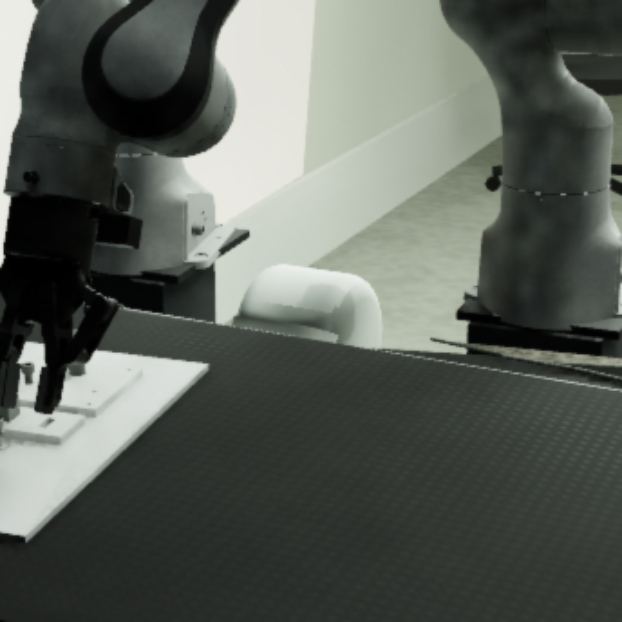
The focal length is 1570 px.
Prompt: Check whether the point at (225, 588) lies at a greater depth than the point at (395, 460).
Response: Nope

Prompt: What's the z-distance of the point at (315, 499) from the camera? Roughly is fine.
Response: Along the camera's viewing axis, the point at (315, 499) is 128 cm out.

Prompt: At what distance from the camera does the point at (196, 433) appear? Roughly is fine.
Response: The depth at the point at (196, 433) is 140 cm.

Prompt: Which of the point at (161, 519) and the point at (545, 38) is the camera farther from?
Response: When the point at (161, 519) and the point at (545, 38) are compared by camera distance, the farther is the point at (545, 38).

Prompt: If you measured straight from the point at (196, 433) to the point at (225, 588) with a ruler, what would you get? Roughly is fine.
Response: From the point at (196, 433) to the point at (225, 588) it is 28 cm.

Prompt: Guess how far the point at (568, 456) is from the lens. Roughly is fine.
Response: The point at (568, 456) lies at roughly 136 cm from the camera.

